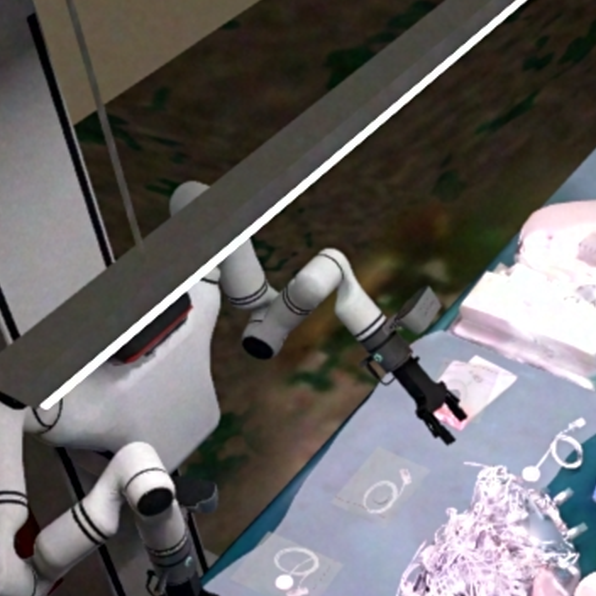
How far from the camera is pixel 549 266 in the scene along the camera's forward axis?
7.617 feet

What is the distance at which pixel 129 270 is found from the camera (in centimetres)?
107.0

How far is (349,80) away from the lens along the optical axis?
1281 mm

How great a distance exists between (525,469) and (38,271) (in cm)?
88.1

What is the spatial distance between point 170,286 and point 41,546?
1.606 feet

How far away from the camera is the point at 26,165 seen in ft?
5.309

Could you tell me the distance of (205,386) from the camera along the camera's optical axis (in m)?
1.804

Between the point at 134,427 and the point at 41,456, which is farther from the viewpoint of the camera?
the point at 41,456

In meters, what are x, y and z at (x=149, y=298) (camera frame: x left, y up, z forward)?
(0.134, -0.001, 1.059)

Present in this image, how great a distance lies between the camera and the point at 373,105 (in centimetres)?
125.3

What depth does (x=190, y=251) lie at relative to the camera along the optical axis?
1.084m

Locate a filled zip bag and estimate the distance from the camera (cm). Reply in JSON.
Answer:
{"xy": [371, 481], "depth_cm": 200.5}

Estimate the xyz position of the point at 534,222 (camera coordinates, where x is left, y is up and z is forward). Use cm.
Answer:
(-49.3, 15.8, 236.9)

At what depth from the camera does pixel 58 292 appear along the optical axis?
1.744 m

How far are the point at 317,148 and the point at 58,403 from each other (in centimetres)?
61.5

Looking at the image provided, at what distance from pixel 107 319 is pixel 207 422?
2.740 feet
